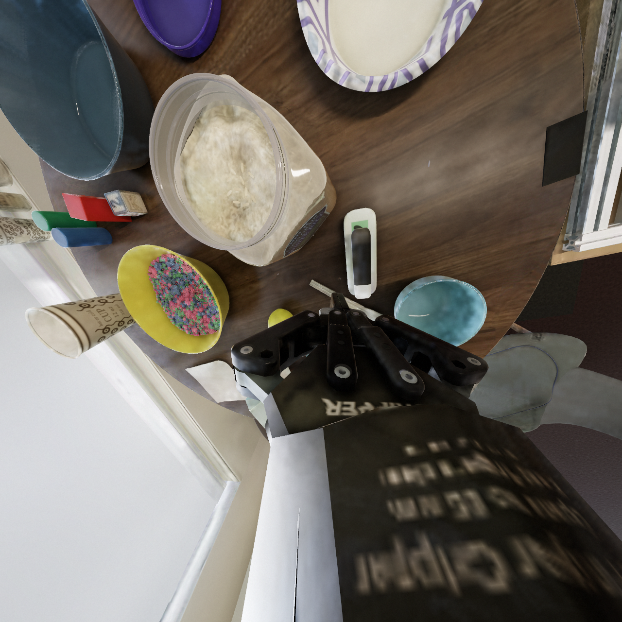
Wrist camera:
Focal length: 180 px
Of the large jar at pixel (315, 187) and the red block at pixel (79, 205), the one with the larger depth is the red block.
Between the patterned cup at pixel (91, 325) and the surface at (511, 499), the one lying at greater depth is the patterned cup at pixel (91, 325).
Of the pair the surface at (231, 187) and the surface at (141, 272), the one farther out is the surface at (141, 272).
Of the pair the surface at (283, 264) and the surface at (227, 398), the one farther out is the surface at (227, 398).
